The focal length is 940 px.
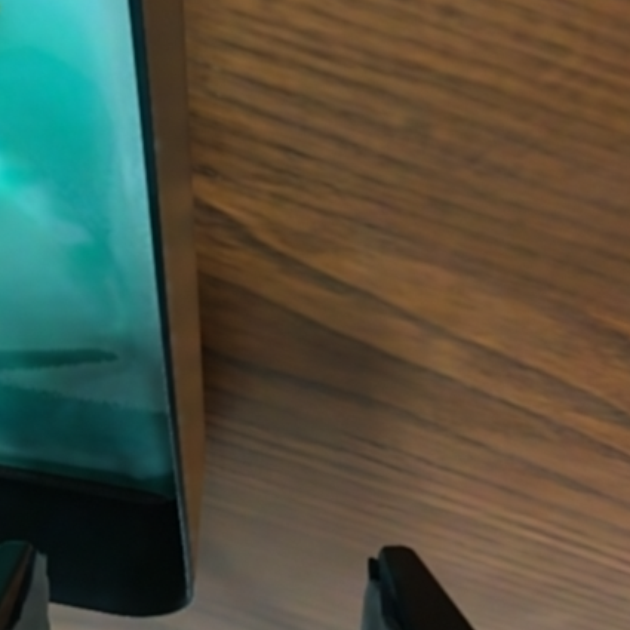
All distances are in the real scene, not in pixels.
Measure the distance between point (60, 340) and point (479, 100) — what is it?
4.17 inches

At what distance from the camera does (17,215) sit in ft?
0.597

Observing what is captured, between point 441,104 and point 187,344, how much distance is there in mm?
65

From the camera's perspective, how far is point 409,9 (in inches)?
6.05

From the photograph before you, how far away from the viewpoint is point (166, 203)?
0.139 metres

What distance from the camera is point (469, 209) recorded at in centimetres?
18.3

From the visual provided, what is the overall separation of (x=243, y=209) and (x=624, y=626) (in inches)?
7.85

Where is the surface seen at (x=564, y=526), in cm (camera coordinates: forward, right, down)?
(26.4, 6.8, 5.9)

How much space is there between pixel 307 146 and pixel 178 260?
0.035 m

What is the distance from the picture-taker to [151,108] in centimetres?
11.8

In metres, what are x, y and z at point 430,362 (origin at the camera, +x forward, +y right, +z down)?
(0.219, 0.026, 0.011)

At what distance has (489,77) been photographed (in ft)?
0.529

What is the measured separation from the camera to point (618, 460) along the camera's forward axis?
0.776 feet

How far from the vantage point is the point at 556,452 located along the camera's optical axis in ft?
0.782

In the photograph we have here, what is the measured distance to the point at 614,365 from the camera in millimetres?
210

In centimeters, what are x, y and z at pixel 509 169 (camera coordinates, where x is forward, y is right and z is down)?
(17.5, 3.4, -2.6)
